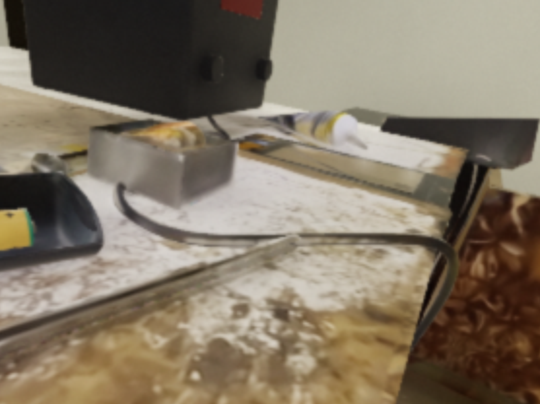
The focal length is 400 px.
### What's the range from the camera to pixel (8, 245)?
about 3.8 inches

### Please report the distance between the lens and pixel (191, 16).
about 12.8 inches

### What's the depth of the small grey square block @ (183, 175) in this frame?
about 5.7 inches

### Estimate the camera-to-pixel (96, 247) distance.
about 3.9 inches

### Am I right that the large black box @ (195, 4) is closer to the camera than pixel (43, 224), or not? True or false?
false

